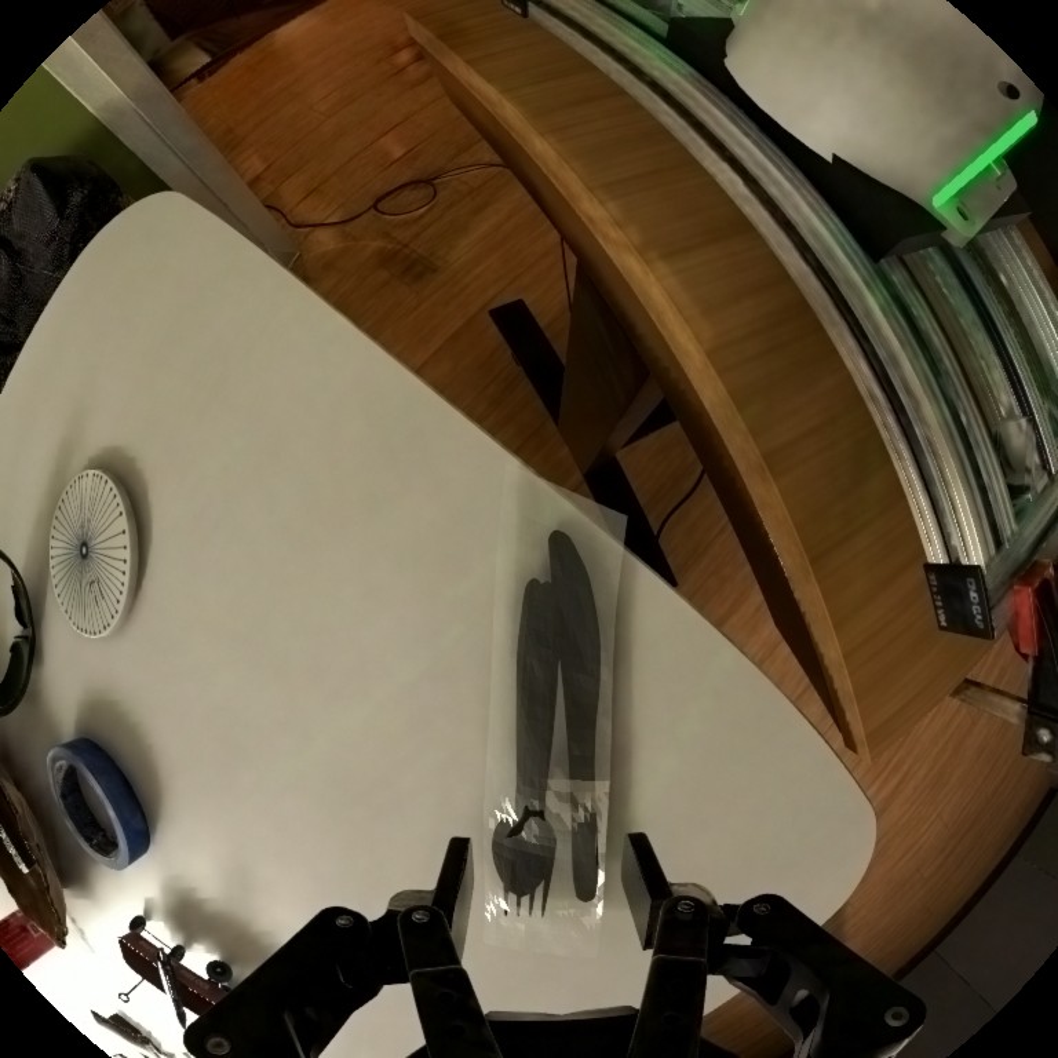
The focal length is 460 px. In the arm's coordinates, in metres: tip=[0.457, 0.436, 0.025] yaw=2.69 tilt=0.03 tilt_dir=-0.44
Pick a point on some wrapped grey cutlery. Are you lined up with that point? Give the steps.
Wrapped grey cutlery: pixel (553, 783)
Spot straight below the gripper: (547, 801)
Offset right in the image: about 0.002 m
Offset up in the image: about 0.009 m
Image right, in the arm's axes = (cos(yaw), sin(yaw)) = (cos(2.69), sin(2.69)) = (-0.900, 0.436)
Image up, in the arm's axes = (-sin(yaw), cos(yaw)) = (-0.436, -0.900)
Move = offset right * image right + offset up * image up = 0.002 * (-0.900, 0.436) + 0.009 * (-0.436, -0.900) = (-0.006, -0.007) m
New position = tip + move = (0.457, 0.436) + (-0.006, -0.007) = (0.451, 0.429) m
Length of the move = sqrt((-0.006)^2 + (-0.007)^2) = 0.009 m
Lined up (within 0.02 m)? 0.009 < 0.02, so yes
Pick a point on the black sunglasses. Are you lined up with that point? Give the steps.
Black sunglasses: pixel (22, 604)
Spot straight below the gripper: (547, 801)
Offset right in the image: about -0.392 m
Offset up in the image: about 0.056 m
Image right, in the arm's axes = (cos(yaw), sin(yaw)) = (cos(2.69), sin(2.69)) = (-0.900, 0.436)
Image up, in the arm's axes = (-sin(yaw), cos(yaw)) = (-0.436, -0.900)
Move = offset right * image right + offset up * image up = -0.392 * (-0.900, 0.436) + 0.056 * (-0.436, -0.900) = (0.328, -0.221) m
New position = tip + move = (0.457, 0.436) + (0.328, -0.221) = (0.785, 0.215) m
Length of the move = sqrt(0.328^2 + (-0.221)^2) = 0.396 m
Lined up (within 0.02 m)? 0.396 >= 0.02, so no
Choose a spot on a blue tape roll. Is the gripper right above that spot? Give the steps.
Blue tape roll: pixel (101, 776)
Spot straight below the gripper: (547, 801)
Offset right in the image: about -0.276 m
Offset up in the image: about -0.044 m (measured parallel to the ground, though from here the point appears above the landing spot)
Image right, in the arm's axes = (cos(yaw), sin(yaw)) = (cos(2.69), sin(2.69)) = (-0.900, 0.436)
Image up, in the arm's axes = (-sin(yaw), cos(yaw)) = (-0.436, -0.900)
Move = offset right * image right + offset up * image up = -0.276 * (-0.900, 0.436) + (-0.044) * (-0.436, -0.900) = (0.268, -0.081) m
New position = tip + move = (0.457, 0.436) + (0.268, -0.081) = (0.725, 0.355) m
Length of the move = sqrt(0.268^2 + (-0.081)^2) = 0.280 m
Lined up (within 0.02 m)? 0.280 >= 0.02, so no
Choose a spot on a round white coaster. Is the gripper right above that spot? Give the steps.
Round white coaster: pixel (105, 532)
Spot straight below the gripper: (547, 801)
Offset right in the image: about -0.252 m
Offset up in the image: about 0.110 m
Image right, in the arm's axes = (cos(yaw), sin(yaw)) = (cos(2.69), sin(2.69)) = (-0.900, 0.436)
Image up, in the arm's axes = (-sin(yaw), cos(yaw)) = (-0.436, -0.900)
Move = offset right * image right + offset up * image up = -0.252 * (-0.900, 0.436) + 0.110 * (-0.436, -0.900) = (0.179, -0.209) m
New position = tip + move = (0.457, 0.436) + (0.179, -0.209) = (0.636, 0.227) m
Length of the move = sqrt(0.179^2 + (-0.209)^2) = 0.275 m
Lined up (within 0.02 m)? 0.275 >= 0.02, so no
